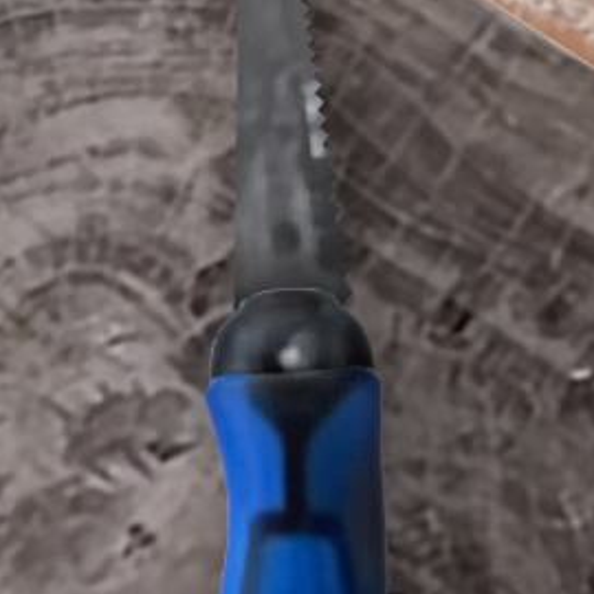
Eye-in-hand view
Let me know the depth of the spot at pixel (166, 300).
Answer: 15.3 centimeters
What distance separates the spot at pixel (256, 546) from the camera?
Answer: 11.2 centimeters
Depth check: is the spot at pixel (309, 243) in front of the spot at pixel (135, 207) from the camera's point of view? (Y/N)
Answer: Y
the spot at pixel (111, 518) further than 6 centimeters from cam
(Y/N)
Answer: Y
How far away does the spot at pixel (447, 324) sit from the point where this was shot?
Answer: 15.4 centimeters
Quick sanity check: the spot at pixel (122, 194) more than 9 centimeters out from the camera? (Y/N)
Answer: Y
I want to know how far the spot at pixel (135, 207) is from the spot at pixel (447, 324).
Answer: 7.5 centimeters
